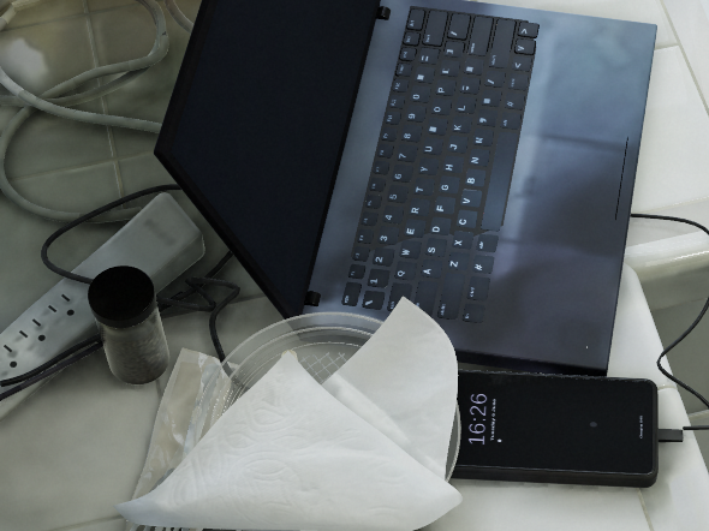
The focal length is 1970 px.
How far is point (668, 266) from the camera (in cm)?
148.0
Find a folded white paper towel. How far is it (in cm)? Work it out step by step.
Pixel: (374, 464)
Edge pixels: (168, 527), (457, 390)
Apparent size = sqrt((457 - 168)^2 + (527 - 390)^2) = 320 px
Physical size: about 21.8 cm
Distance from the camera = focal length * physical size / apparent size = 1970 * 21.8 / 320 = 134.2 cm
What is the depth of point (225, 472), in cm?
131.8
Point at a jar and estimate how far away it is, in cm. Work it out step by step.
Pixel: (137, 361)
Edge pixels: (106, 355), (165, 339)
Apparent size = sqrt((165 - 106)^2 + (355 - 339)^2) = 61 px
Physical size: about 4.3 cm
Distance from the camera = focal length * physical size / apparent size = 1970 * 4.3 / 61 = 138.9 cm
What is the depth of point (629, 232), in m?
1.497
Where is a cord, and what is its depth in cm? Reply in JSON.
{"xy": [121, 123], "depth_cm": 153.3}
